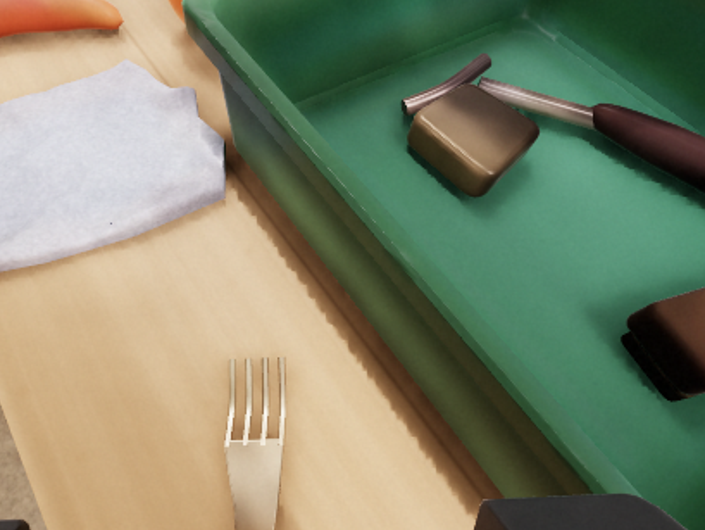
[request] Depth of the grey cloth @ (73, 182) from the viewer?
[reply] About 19.5 cm.
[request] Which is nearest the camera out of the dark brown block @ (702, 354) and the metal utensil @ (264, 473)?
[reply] The metal utensil.
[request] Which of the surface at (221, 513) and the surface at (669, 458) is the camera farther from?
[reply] The surface at (669, 458).
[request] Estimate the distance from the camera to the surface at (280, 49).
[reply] About 23.1 cm.
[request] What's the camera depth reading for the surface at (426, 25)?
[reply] About 28.6 cm.
